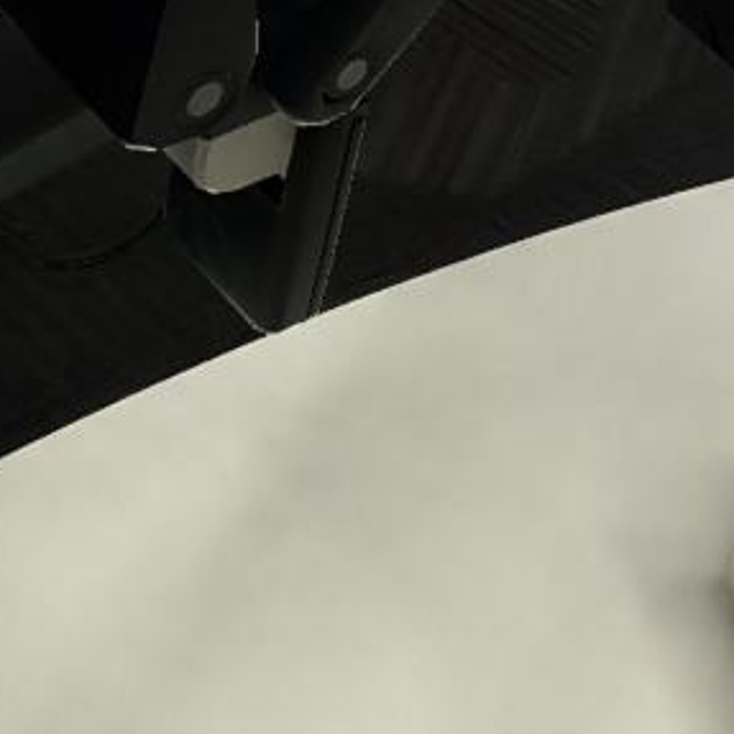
[request] Tell me the distance between the camera and the spot at pixel (300,354). Roughly is fine. Say it as you would aloud.
[reply] Fifty-seven centimetres
[request] ok so the spot at pixel (433,164) and the spot at pixel (712,397), which one is further away from the camera in this shot
[reply] The spot at pixel (433,164)
[request] Tell me if the spot at pixel (436,292) is farther away than the spot at pixel (436,709). Answer yes or no.
[reply] Yes
[request] From the camera, how far is the spot at pixel (566,354)? Roughly is fine. Say it as you would aloud.
[reply] Fifty-seven centimetres
[request] How far off is the spot at pixel (548,525) from whoever took this picture? Roughly is fine. Say it as you would aloud.
[reply] Fifty-three centimetres
